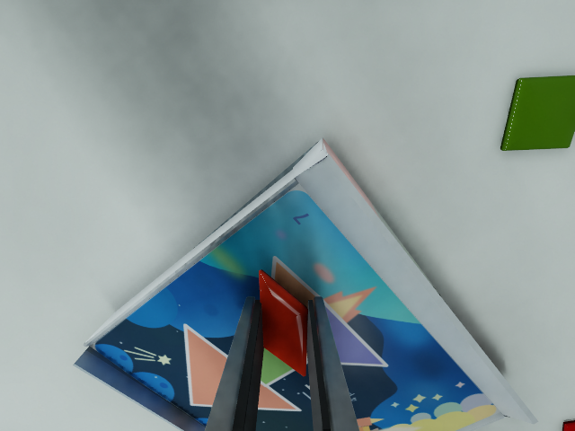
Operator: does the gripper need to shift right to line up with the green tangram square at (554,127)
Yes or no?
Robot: Yes.
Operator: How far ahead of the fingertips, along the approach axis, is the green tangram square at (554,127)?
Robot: 26mm more.
